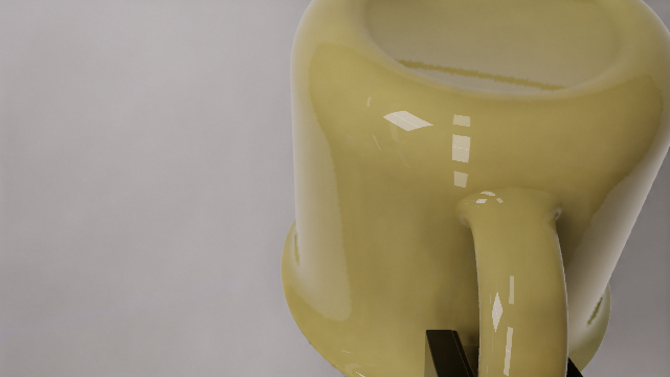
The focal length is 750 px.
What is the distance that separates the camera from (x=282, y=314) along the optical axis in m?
0.299

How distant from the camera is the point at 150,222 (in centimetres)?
28.9

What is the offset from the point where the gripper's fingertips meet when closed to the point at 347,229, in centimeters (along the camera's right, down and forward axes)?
(-3.1, -3.2, 0.1)

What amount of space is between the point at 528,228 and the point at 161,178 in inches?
7.08

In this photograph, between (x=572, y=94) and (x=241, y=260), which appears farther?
(x=241, y=260)

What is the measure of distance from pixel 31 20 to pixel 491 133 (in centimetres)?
19.8

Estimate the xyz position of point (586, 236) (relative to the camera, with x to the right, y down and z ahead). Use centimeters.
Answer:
(5.2, 1.0, 15.5)

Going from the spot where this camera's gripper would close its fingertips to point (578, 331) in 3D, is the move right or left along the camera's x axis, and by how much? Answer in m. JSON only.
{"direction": "right", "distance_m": 0.028}

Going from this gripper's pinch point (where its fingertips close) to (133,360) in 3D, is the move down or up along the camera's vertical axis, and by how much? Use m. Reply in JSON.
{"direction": "down", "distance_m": 0.030}

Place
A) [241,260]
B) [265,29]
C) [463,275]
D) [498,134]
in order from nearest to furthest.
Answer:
[498,134] → [463,275] → [265,29] → [241,260]

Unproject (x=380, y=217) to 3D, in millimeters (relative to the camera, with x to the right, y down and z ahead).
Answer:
(9, 6, 155)

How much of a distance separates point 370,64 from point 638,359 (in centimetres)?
21.3

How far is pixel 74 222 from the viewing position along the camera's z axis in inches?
11.42

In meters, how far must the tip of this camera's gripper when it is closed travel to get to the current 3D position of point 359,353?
0.038

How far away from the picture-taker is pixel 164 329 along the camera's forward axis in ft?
0.991

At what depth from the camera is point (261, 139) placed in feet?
0.916

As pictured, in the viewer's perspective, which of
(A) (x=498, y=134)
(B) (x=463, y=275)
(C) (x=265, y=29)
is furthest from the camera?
(C) (x=265, y=29)

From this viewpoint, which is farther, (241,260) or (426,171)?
(241,260)

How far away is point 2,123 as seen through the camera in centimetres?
28.0

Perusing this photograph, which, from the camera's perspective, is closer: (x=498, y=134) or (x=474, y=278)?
(x=498, y=134)

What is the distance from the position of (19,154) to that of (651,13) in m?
0.225

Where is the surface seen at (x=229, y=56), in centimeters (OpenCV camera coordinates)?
(-3.8, -4.8, 27.1)

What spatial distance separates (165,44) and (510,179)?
169mm

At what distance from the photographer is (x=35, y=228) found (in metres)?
0.291

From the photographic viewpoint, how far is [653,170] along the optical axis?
0.155 meters

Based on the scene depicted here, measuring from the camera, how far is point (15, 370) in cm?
30.9

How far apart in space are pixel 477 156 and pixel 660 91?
41 mm
